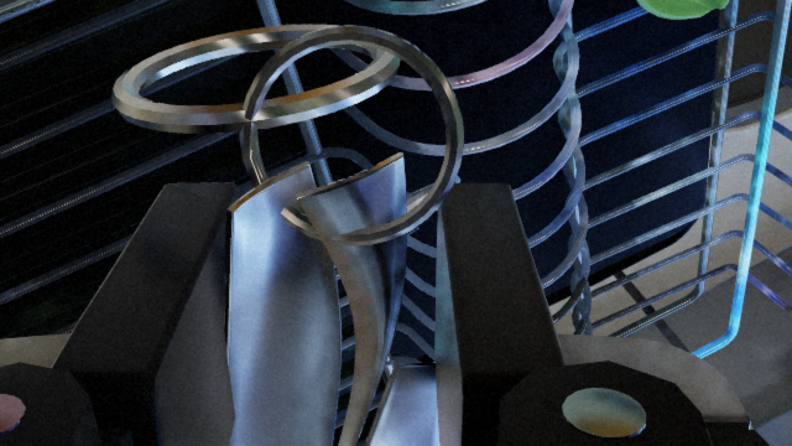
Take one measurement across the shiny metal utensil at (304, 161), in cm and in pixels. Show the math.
Actual span ≈ 4.1 cm
Edge pixels: (259, 28), (379, 379)
Apparent span = sqrt((379 - 259)^2 + (379 - 28)^2) = 371 px
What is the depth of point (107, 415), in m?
0.062
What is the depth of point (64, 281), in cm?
32.4
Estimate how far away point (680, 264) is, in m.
0.626
